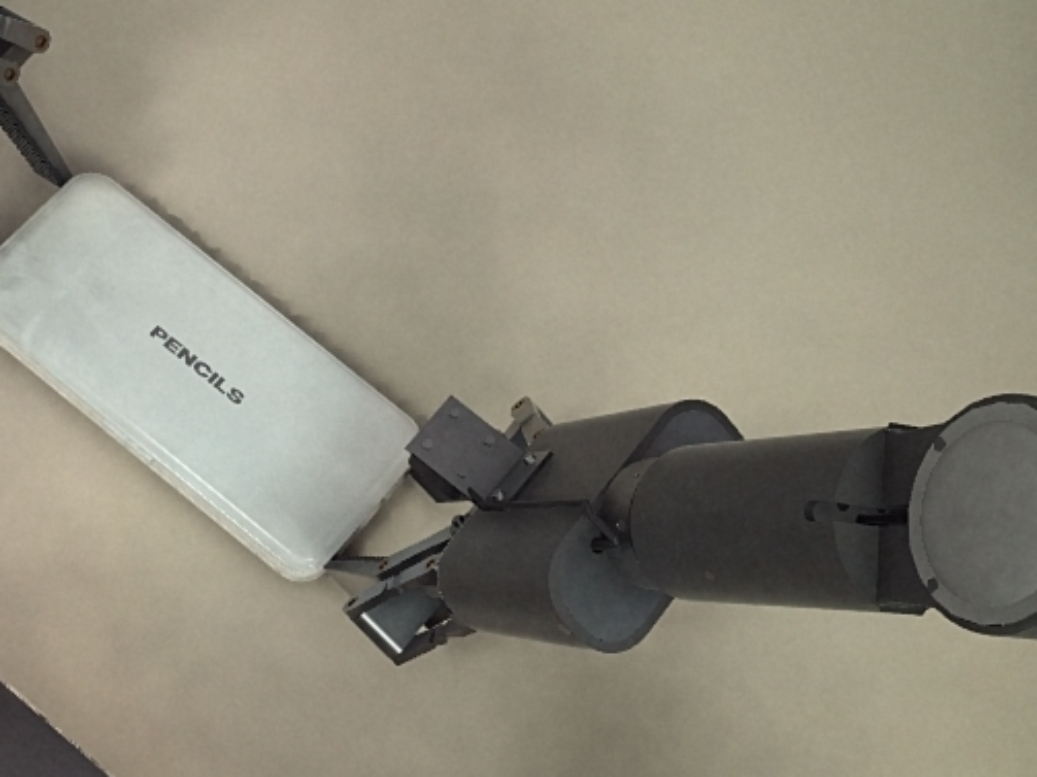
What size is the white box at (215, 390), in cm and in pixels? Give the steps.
Real size ≈ 20.2 cm
Endpoints: (18, 229), (371, 517)
Apparent size = √((371 - 18)² + (517 - 229)²) = 456 px
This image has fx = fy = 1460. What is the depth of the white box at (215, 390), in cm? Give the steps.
Distance = focal length × real size / apparent size = 1460 × 20.2 / 456 = 64.7 cm
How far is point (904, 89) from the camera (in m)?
0.763
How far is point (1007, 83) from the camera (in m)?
0.772
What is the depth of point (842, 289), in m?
0.720
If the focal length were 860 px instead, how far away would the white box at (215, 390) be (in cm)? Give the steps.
Distance = focal length × real size / apparent size = 860 × 20.2 / 456 = 38.1 cm
